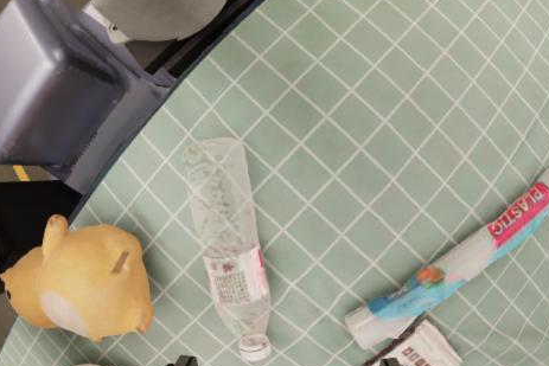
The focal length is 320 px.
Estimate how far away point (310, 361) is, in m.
0.308
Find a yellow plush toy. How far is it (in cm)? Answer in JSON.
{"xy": [55, 280], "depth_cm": 21.1}
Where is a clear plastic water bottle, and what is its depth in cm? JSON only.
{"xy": [243, 314], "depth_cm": 25.9}
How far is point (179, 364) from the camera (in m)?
0.111
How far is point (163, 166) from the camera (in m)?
0.324
